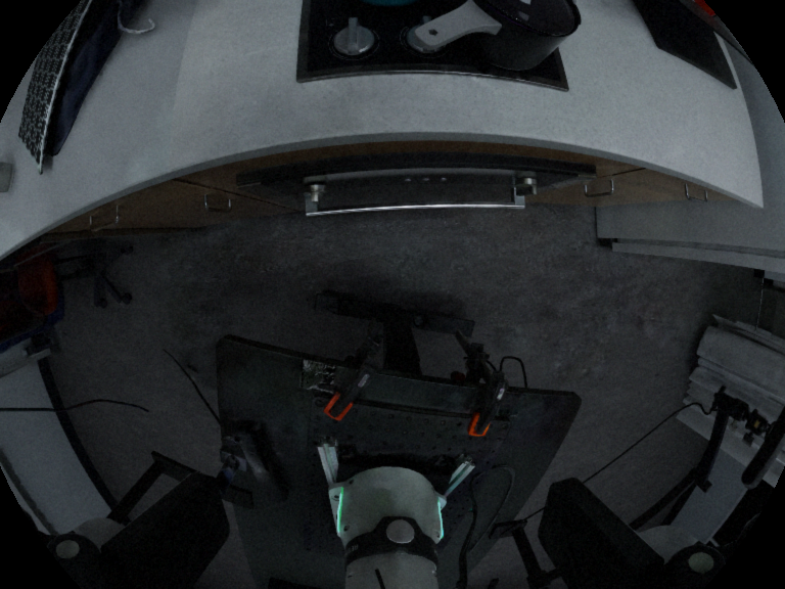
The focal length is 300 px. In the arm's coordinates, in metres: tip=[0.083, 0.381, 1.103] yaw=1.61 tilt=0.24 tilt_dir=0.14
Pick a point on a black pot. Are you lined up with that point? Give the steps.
Black pot: pixel (491, 43)
Spot straight below the gripper: (384, 255)
Gap right in the picture ≈ 0.099 m
Gap up in the picture ≈ 0.261 m
Picture right, in the arm's axes = (cos(yaw), sin(yaw)) = (cos(1.61), sin(1.61)) = (-0.039, 0.999)
Picture up, in the arm's axes = (-sin(yaw), cos(yaw)) = (-0.999, -0.039)
Move = gap right × picture right + gap up × picture up = 0.099 × (-0.039, 0.999) + 0.261 × (-0.999, -0.039) = (-0.265, 0.089) m
Goal = tip + move = (0.083, 0.381) + (-0.265, 0.089) = (-0.182, 0.470) m
Length of the move = √((-0.265)² + 0.089²) = 0.280 m
Lined up (within 0.02 m)? 0.280 ≥ 0.02, so no
